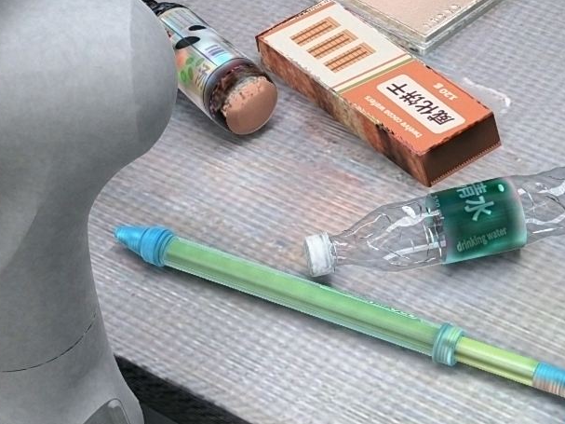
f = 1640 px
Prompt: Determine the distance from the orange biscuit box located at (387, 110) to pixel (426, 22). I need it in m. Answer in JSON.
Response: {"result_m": 0.15}

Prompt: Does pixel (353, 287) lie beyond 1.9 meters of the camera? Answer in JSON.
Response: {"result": false}

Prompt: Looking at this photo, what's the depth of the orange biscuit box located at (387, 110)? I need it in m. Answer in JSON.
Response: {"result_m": 1.40}

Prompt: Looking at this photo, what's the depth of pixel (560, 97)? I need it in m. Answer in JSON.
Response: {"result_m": 1.45}

